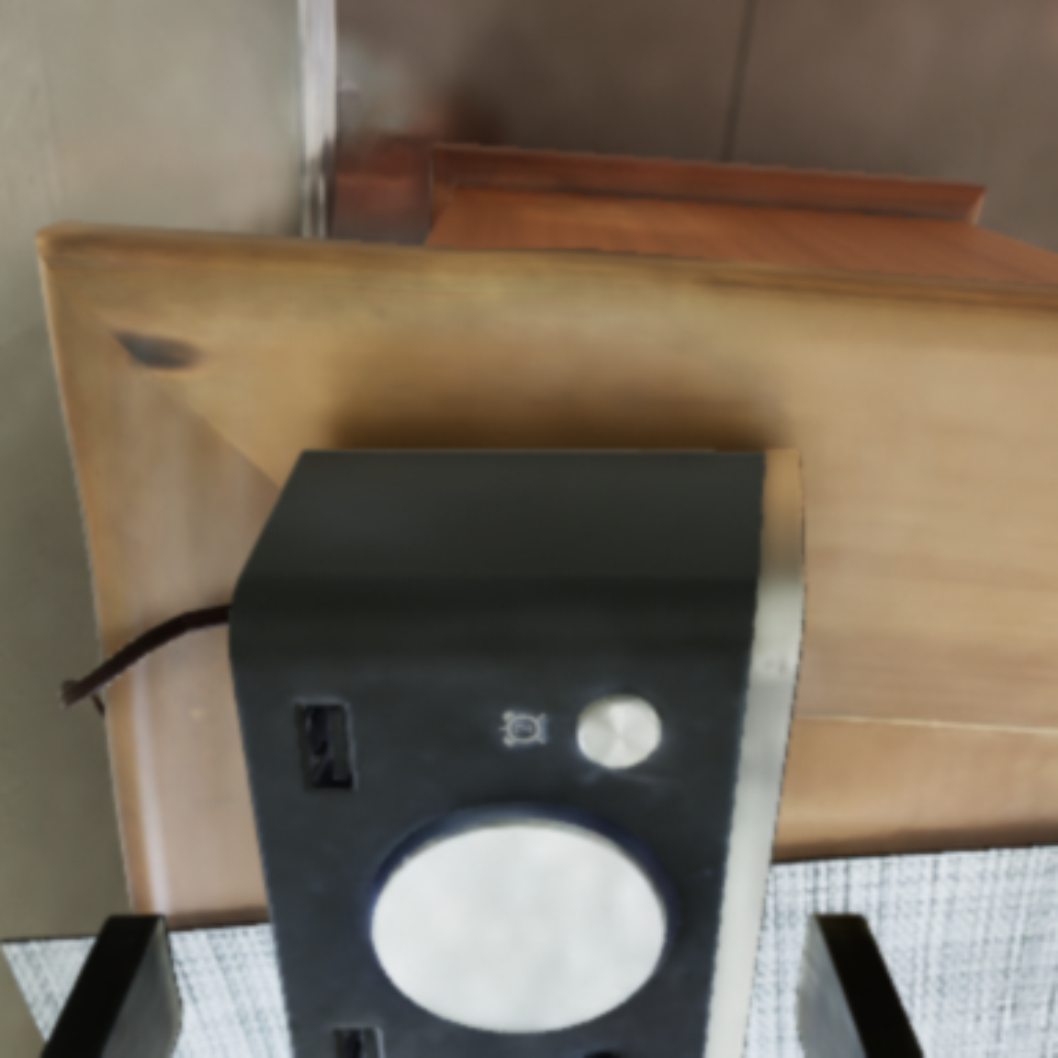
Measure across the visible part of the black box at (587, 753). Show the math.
Actual size ≈ 6.8 cm
Edge pixels: (243, 753), (787, 753)
Size in the image = 787 − 243 = 544 px
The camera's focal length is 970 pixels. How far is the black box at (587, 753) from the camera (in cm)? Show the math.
Depth = focal length × actual size ÷ size in the image = 970 × 6.8 ÷ 544 = 12.1 cm
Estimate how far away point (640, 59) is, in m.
0.718
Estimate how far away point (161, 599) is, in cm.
18.5
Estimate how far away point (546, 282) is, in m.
0.164
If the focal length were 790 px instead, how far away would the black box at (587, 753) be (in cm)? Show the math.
Depth = focal length × actual size ÷ size in the image = 790 × 6.8 ÷ 544 = 9.9 cm
